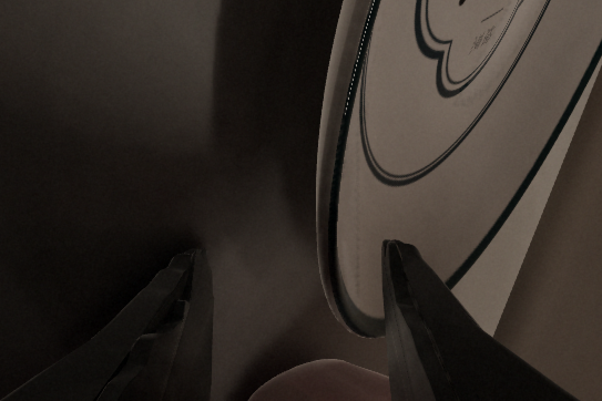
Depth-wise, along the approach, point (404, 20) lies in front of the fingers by four centimetres.
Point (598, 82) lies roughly thirty-two centimetres from the fingertips.
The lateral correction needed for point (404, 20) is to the right.
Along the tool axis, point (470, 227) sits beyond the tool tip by six centimetres.
